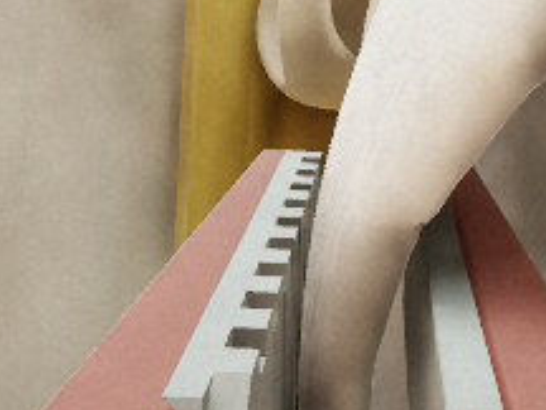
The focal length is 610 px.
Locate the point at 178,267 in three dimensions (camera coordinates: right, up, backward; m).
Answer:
(-0.006, -0.004, -0.046)

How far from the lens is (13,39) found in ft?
1.406

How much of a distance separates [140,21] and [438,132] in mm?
485

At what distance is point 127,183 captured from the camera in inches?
19.64

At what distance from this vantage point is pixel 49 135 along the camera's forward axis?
0.453 meters

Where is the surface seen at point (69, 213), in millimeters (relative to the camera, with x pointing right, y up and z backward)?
(-137, -2, -471)

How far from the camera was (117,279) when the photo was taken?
50.4cm

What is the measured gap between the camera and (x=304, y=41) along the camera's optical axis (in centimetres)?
39.7

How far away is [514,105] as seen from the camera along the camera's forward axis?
0.034m

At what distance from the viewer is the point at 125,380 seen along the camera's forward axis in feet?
0.114

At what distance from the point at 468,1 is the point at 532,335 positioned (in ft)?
0.069

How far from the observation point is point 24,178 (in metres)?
0.447

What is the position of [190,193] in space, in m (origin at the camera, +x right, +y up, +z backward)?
(-0.055, 0.012, -0.475)

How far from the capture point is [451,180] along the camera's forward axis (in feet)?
0.120
